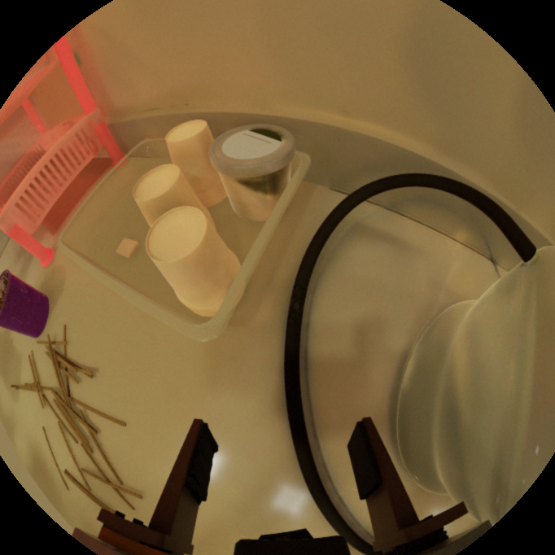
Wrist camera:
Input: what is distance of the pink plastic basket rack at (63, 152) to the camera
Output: Depth: 14.5 in.
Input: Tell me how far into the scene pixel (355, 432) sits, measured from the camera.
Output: Close to 3.5 in.
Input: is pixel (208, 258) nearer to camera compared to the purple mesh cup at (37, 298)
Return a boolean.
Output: true
